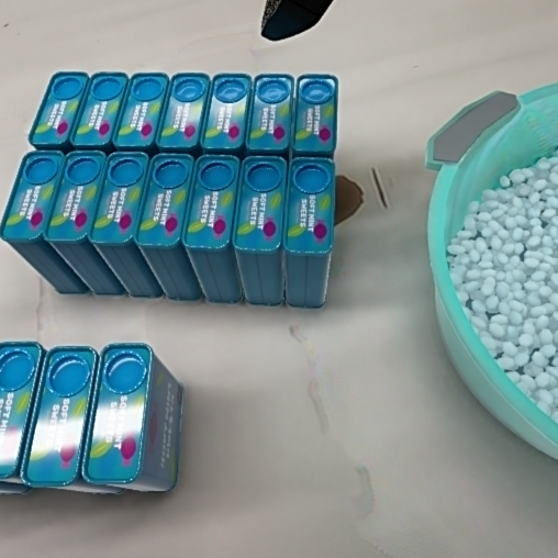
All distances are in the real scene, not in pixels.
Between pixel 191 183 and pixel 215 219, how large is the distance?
0.121 ft

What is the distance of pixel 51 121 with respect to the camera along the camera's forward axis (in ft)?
1.337

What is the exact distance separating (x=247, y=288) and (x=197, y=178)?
0.319 feet

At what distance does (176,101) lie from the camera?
41.2cm

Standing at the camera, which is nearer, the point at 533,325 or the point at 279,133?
the point at 533,325

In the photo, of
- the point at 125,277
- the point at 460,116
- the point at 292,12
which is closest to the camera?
the point at 292,12

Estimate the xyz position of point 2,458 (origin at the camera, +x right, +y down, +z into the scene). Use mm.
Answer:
(-166, 108, 290)

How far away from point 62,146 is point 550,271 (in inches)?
15.69

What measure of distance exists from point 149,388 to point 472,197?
307 mm

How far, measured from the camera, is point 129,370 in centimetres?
31.4

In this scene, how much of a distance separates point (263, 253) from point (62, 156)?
0.187 m

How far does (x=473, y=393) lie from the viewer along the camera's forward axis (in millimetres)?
386

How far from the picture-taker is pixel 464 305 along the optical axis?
1.209 ft

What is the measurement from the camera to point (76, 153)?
0.389 meters

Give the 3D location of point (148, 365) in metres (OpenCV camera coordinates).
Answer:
(-0.083, 0.055, 0.310)

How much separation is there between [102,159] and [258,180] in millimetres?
128

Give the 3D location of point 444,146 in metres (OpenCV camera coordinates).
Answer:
(0.121, -0.097, 0.365)

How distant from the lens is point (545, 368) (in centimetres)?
33.8

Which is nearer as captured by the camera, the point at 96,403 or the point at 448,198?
the point at 96,403

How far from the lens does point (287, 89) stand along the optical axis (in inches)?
16.24

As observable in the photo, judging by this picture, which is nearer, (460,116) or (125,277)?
(460,116)

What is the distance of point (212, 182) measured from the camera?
0.377m

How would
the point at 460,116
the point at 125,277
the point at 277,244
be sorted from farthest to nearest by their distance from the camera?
the point at 125,277
the point at 460,116
the point at 277,244
